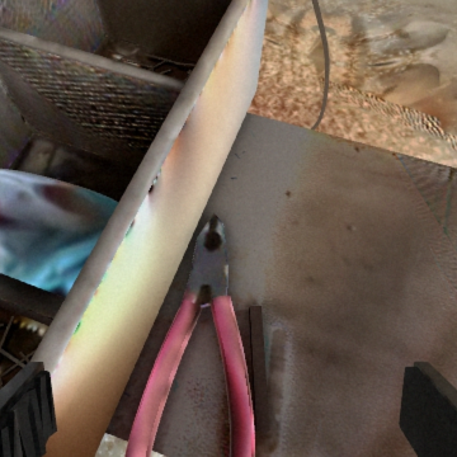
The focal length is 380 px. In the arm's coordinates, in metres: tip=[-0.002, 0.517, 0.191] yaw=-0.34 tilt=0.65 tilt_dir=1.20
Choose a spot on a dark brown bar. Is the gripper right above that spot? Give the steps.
Dark brown bar: at (262, 373)
Spot straight below the gripper: (220, 402)
Error right in the picture ~ 0.029 m
Error up in the picture ~ 0.018 m
Picture right, in the arm's axes = (cos(yaw), sin(yaw)) = (cos(-0.34), sin(-0.34)) = (0.943, -0.333)
Picture up, in the arm's axes = (-sin(yaw), cos(yaw)) = (0.333, 0.943)
Move = error right * picture right + error up * picture up = 0.029 * (0.943, -0.333) + 0.018 * (0.333, 0.943) = (0.033, 0.007) m
New position = tip + move = (-0.002, 0.517) + (0.033, 0.007) = (0.031, 0.524) m
Distance to move = sqrt(0.033**2 + 0.007**2) = 0.034 m
Lined up (within 0.02 m)? 0.034 >= 0.02, so no
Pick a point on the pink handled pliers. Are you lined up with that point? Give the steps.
Pink handled pliers: at (213, 274)
Spot straight below the gripper: (220, 402)
Error right in the picture ~ -0.007 m
Error up in the picture ~ 0.088 m
Picture right, in the arm's axes = (cos(yaw), sin(yaw)) = (cos(-0.34), sin(-0.34)) = (0.943, -0.333)
Picture up, in the arm's axes = (-sin(yaw), cos(yaw)) = (0.333, 0.943)
Move = error right * picture right + error up * picture up = -0.007 * (0.943, -0.333) + 0.088 * (0.333, 0.943) = (0.023, 0.085) m
New position = tip + move = (-0.002, 0.517) + (0.023, 0.085) = (0.021, 0.602) m
Distance to move = sqrt(0.023**2 + 0.085**2) = 0.088 m
Lined up (within 0.02 m)? 0.088 >= 0.02, so no
